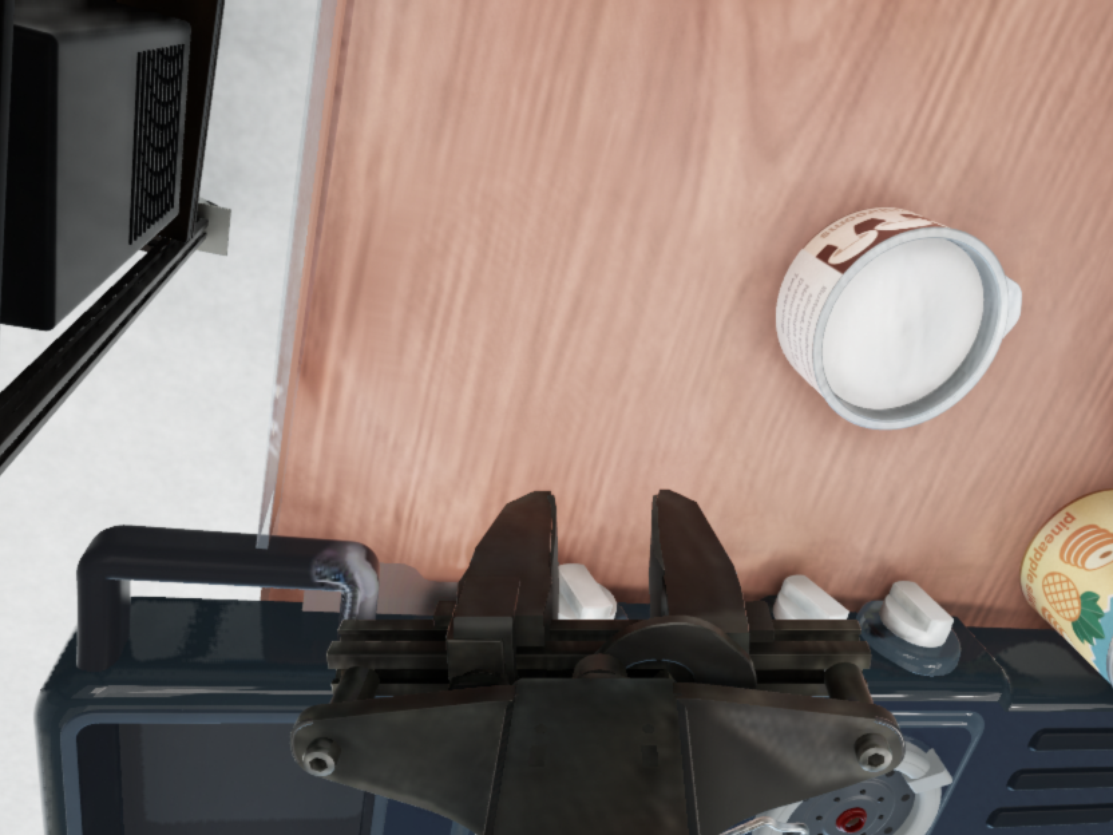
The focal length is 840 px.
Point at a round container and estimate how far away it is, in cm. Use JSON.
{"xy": [899, 287], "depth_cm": 26.4}
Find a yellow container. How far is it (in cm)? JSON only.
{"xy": [1108, 574], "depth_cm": 32.4}
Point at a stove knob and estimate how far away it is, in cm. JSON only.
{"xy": [919, 613], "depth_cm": 33.2}
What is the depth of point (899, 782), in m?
0.340
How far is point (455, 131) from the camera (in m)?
0.239
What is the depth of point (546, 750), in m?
0.125
